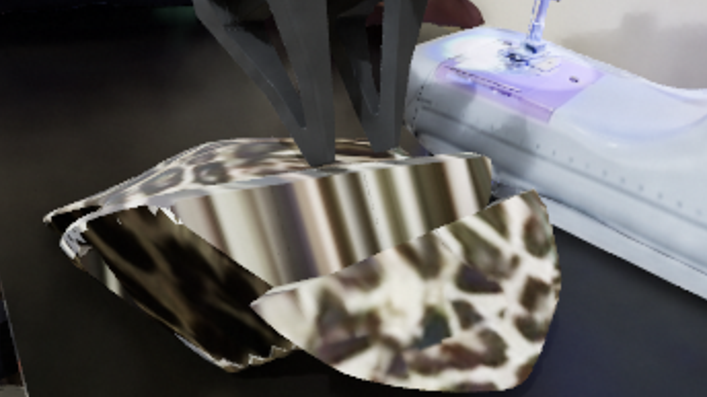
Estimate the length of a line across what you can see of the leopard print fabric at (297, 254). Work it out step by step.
Physical size ≈ 18.5 cm
Edges: (57, 232), (560, 279)
Size in the image = sqrt((560 - 57)^2 + (279 - 232)^2) = 505 px
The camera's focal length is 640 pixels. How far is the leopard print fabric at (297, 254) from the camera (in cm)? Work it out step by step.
Depth = focal length * physical size / size in the image = 640 * 18.5 / 505 = 23.4 cm
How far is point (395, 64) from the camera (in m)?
0.243
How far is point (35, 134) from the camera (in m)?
0.385
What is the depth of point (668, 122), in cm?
35.0
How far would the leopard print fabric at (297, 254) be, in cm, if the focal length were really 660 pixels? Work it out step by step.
Depth = focal length * physical size / size in the image = 660 * 18.5 / 505 = 24.2 cm
